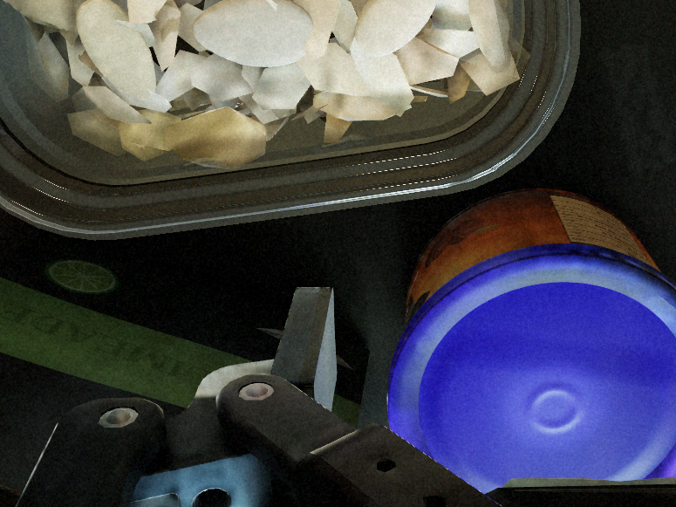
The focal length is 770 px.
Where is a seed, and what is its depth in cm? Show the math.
Pixel: (129, 60)
Endpoints: (96, 65), (141, 33)
Apparent span = sqrt((141 - 96)^2 + (65 - 33)^2) = 55 px
True span ≈ 1.4 cm
Depth = focal length * true span / apparent span = 770 * 1.4 / 55 = 19.6 cm
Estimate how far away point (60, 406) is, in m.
0.178
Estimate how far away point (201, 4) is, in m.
0.186
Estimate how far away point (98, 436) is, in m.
0.102
